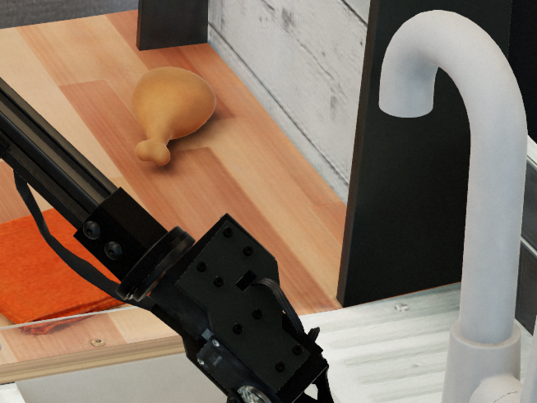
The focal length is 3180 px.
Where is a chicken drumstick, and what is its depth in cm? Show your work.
Position in the image: (166, 114)
Edges: (135, 85), (187, 134)
Size in the image = √((187 − 135)² + (134 − 85)²) = 71 px
True size ≈ 4.5 cm
Depth = focal length × true size / size in the image = 3180 × 4.5 / 71 = 201.5 cm
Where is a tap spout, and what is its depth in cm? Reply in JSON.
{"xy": [497, 187], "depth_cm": 149.8}
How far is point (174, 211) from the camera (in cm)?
181.1
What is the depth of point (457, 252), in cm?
172.9
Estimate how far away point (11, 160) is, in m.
1.45
